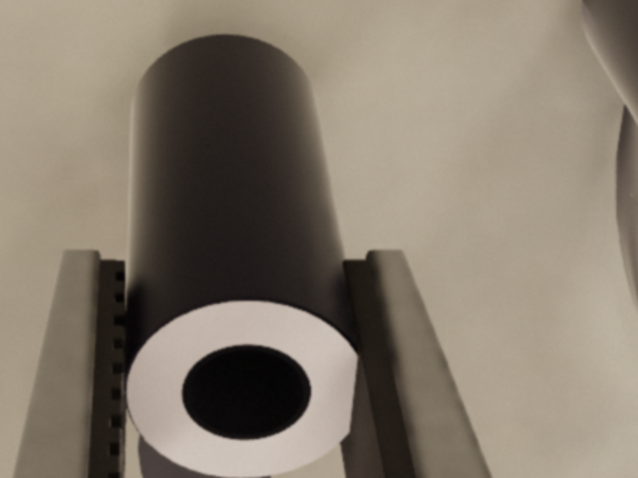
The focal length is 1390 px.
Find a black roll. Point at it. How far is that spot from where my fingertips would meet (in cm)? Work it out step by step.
Where the fingertips would meet: at (231, 329), depth: about 17.1 cm
Black roll: at (248, 256), depth: about 15.5 cm
Forward = object depth - fingertip depth = 15.5 - 17.1 = -1.6 cm
Right of the fingertips: about 0.1 cm
Down from the fingertips: about -0.9 cm
Distance = sqrt(forward^2 + right^2 + down^2) = sqrt((-1.6)^2 + 0.1^2 + (-0.9)^2) = 1.8 cm
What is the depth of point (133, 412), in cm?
15.9
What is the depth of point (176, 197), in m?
0.168
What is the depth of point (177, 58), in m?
0.195
